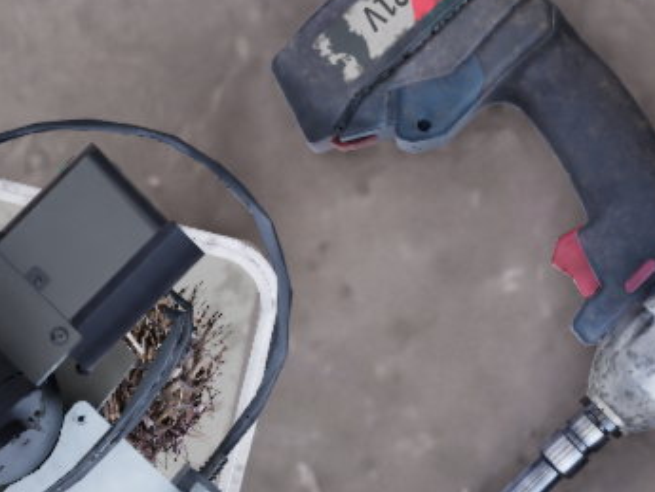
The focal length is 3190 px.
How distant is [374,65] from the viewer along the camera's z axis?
4.493 feet

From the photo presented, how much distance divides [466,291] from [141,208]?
0.377 meters

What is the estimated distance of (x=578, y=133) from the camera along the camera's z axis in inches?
54.58

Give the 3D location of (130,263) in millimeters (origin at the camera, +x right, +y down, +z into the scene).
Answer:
(-67, 6, 1084)

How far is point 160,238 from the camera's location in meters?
1.091

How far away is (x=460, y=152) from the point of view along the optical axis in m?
1.439

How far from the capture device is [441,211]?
4.714 feet

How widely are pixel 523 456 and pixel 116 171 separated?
0.394m

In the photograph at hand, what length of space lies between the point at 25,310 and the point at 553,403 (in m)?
0.406

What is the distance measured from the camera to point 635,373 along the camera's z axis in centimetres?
137.2

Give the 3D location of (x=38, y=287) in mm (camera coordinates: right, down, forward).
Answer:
(-97, 14, 1077)

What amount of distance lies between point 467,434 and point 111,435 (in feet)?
1.080

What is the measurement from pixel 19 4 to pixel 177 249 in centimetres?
38.4

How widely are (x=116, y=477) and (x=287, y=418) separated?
255 millimetres

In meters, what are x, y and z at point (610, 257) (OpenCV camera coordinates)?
(0.123, 0.005, 1.384)

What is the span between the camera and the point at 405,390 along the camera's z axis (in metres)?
1.430

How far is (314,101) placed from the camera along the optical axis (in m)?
1.370

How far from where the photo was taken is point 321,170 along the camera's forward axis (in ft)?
4.732
